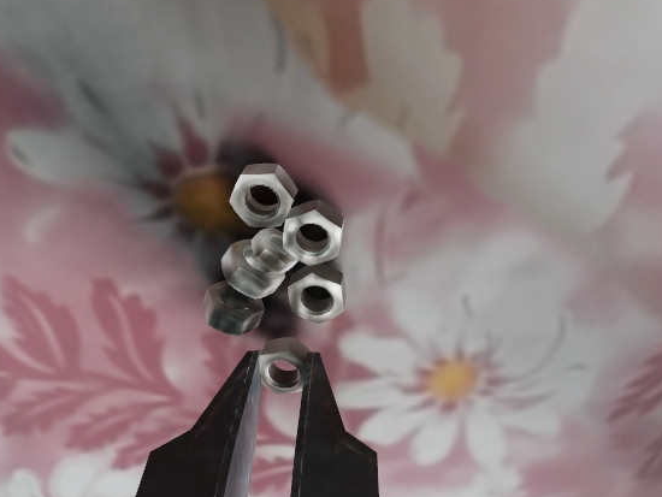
Input: is the camera less than 60 mm away from the spot at (10,312)
A: No
B: Yes
Output: A
Input: what depth is the spot at (503,3) at
A: 103 mm
B: 207 mm
Output: A
Input: How far is the hex nut at (275,382) from where the picture was taken?
A: 287 mm
B: 29 mm
C: 134 mm
D: 62 mm
Output: C
Input: Camera distance of the spot at (69,240)?
A: 195 mm
B: 135 mm
Output: B
Input: I'm checking: the spot at (55,459) further than 80 mm from the camera?
A: Yes
B: No
Output: A
